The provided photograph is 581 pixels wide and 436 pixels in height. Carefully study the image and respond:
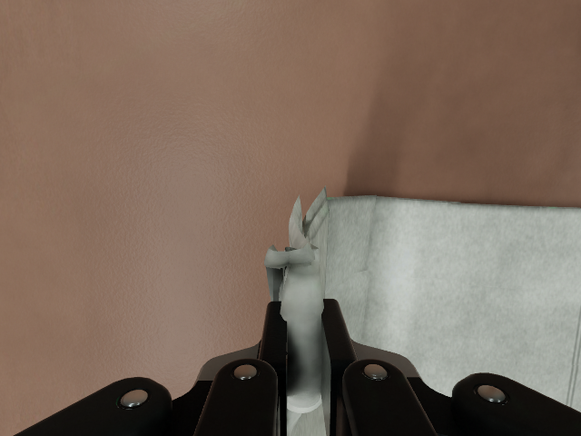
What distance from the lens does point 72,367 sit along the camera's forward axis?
1.115 ft

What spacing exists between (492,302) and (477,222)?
0.241 ft

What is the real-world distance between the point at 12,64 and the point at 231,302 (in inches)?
10.85

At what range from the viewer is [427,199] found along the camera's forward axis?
305 millimetres

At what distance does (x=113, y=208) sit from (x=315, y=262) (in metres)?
0.266

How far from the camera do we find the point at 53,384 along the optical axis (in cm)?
34.4

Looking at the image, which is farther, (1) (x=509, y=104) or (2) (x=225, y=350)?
(2) (x=225, y=350)

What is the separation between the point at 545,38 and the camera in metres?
0.282

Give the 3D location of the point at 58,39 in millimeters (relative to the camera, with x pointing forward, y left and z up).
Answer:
(292, 192, 148)

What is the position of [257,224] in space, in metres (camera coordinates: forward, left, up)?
(0.312, 0.029, -0.006)

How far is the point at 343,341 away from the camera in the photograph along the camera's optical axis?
0.081 metres

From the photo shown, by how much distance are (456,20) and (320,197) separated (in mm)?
196

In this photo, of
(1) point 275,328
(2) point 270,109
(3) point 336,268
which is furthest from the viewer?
(2) point 270,109

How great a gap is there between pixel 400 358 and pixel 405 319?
0.837 ft

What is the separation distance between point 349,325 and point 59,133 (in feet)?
0.984

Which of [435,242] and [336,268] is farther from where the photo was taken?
[435,242]

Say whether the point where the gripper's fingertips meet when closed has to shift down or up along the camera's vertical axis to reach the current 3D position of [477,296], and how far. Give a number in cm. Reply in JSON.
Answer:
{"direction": "down", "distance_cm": 3.4}

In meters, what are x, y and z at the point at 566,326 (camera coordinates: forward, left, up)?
(0.313, -0.246, -0.096)

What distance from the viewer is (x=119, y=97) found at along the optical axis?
29.8cm

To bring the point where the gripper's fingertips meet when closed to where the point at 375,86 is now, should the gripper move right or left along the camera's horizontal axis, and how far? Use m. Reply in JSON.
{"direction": "right", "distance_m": 0.066}

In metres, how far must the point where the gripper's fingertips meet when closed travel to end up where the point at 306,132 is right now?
0.216

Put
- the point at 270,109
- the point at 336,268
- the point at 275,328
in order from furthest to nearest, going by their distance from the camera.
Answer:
the point at 270,109 → the point at 336,268 → the point at 275,328

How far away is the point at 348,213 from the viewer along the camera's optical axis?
0.884 ft

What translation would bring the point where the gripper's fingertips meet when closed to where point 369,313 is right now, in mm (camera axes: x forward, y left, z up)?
(205, -68, -51)

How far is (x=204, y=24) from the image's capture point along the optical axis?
0.287m

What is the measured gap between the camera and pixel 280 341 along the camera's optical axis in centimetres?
8.3

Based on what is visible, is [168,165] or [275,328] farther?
[168,165]
